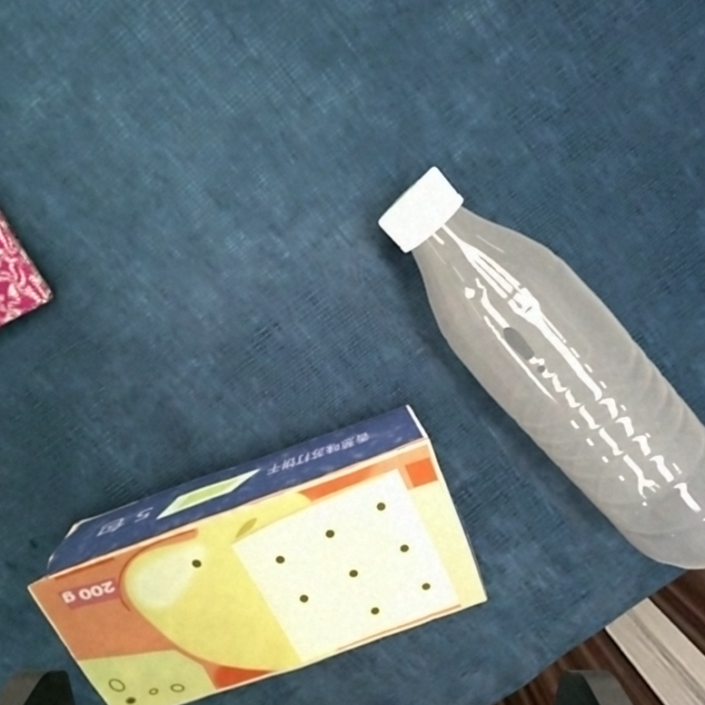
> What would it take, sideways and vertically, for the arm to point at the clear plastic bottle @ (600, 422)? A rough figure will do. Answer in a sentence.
Along its own axes, the gripper should go toward the clear plastic bottle @ (600, 422) by 12 centimeters to the right and 0 centimeters up.
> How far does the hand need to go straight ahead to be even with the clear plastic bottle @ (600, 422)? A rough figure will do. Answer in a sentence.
Measured along the approach axis, the fingertips are short of the clear plastic bottle @ (600, 422) by 11 centimeters.
